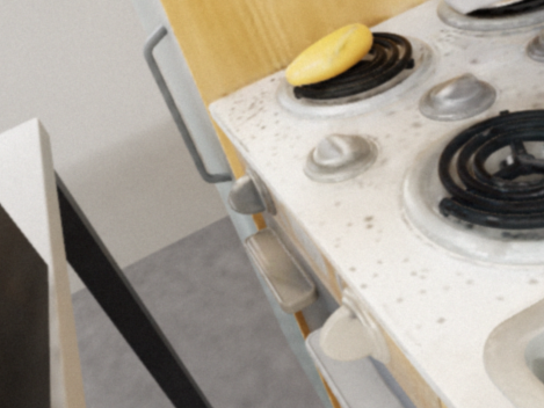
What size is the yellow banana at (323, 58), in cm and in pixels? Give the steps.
Real span ≈ 7.5 cm
Edge pixels: (286, 77), (372, 35)
Span in the image = √((372 − 286)² + (77 − 35)²) = 96 px
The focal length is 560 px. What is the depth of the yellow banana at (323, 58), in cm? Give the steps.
Depth = focal length × real span / span in the image = 560 × 7.5 / 96 = 43.8 cm
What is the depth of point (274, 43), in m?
0.503
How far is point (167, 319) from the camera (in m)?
1.391
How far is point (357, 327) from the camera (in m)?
0.337
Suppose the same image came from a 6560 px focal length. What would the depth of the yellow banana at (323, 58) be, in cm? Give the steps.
Depth = focal length × real span / span in the image = 6560 × 7.5 / 96 = 512.5 cm
